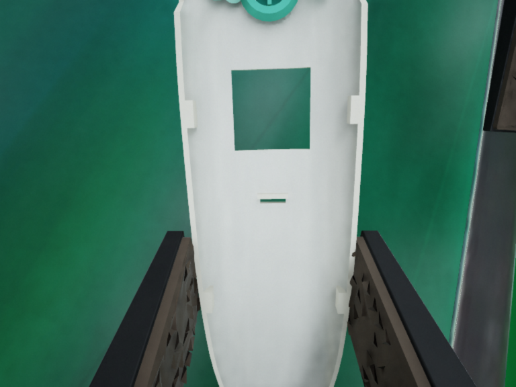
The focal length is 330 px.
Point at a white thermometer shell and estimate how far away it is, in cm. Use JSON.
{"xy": [304, 246], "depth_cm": 8.9}
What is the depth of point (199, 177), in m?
0.08
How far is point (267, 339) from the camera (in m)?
0.10
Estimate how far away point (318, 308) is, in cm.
9.1
